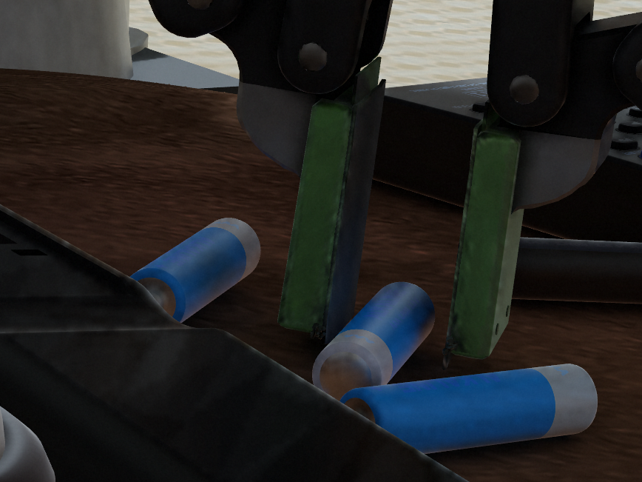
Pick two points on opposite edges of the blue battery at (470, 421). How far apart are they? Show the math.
Actual size: about 1.0 cm
Opposite edges: (465, 375), (474, 447)
Apparent size = sqrt((474 - 465)^2 + (447 - 375)^2) = 73 px
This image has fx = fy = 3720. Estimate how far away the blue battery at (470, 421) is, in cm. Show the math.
Distance = focal length * actual size / apparent size = 3720 * 1.0 / 73 = 51.0 cm
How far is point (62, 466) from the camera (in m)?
0.451
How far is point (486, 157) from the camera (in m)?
0.560
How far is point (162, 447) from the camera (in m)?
0.443
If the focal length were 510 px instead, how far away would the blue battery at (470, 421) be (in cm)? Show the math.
Distance = focal length * actual size / apparent size = 510 * 1.0 / 73 = 7.0 cm
